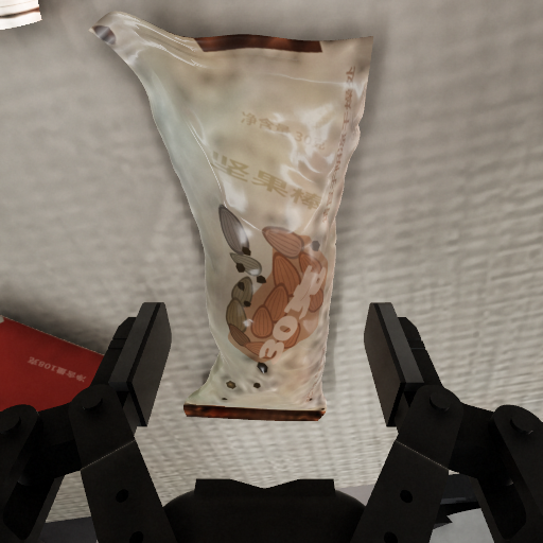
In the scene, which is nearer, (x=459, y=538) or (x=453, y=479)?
(x=459, y=538)

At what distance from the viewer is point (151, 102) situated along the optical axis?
0.372 feet

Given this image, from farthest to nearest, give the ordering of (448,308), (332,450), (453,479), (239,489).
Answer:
(453,479)
(332,450)
(448,308)
(239,489)

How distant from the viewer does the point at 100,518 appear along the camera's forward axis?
0.236 feet

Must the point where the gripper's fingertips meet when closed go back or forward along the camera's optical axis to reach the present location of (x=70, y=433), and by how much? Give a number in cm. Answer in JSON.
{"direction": "back", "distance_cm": 4.6}

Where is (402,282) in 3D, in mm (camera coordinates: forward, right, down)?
(178, 62, 5)

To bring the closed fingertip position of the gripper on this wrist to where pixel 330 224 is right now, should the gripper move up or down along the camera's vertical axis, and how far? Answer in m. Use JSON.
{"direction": "up", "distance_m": 0.034}

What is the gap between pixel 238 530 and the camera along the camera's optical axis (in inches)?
2.97

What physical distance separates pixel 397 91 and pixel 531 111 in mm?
50

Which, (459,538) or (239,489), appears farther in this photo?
(459,538)

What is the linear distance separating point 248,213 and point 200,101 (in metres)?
0.036

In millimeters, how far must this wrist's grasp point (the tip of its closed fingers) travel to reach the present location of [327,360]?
81

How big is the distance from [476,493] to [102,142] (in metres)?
0.165

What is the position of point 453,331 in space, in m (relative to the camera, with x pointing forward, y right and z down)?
(0.197, 0.096, 0.032)

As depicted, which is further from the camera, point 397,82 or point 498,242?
point 498,242

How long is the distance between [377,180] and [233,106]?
67 mm

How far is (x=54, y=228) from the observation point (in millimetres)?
161

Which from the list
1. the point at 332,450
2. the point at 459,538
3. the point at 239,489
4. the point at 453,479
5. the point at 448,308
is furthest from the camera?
the point at 453,479

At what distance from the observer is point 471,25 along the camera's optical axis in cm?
11.9

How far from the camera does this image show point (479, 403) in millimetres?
234

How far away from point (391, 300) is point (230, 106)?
12.1cm

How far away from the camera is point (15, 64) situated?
12.5 cm

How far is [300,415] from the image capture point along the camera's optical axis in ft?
0.694

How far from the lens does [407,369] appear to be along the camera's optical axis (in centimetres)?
10.8

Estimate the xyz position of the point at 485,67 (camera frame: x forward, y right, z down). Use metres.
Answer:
(0.126, 0.072, -0.068)

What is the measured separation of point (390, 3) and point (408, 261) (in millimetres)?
99

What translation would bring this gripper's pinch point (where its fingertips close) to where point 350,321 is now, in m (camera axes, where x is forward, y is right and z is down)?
(0.050, 0.042, 0.009)
